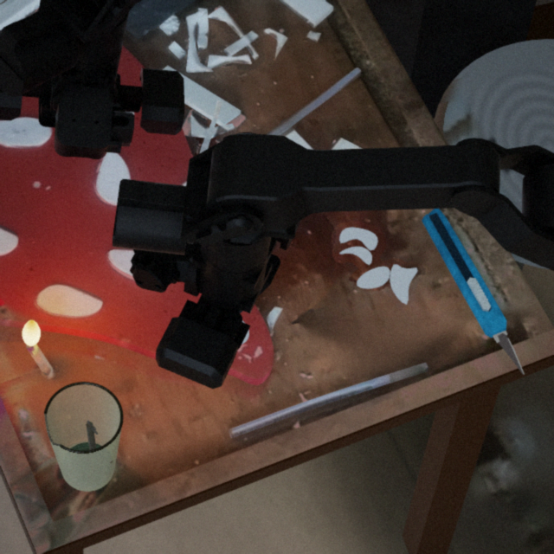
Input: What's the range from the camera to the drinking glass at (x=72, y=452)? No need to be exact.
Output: The depth is 1.9 metres.
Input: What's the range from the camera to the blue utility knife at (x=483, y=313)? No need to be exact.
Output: The depth is 2.1 metres.
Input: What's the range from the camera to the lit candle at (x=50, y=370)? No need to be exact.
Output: The depth is 2.0 metres.
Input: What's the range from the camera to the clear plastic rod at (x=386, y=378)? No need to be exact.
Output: The depth is 2.0 metres.
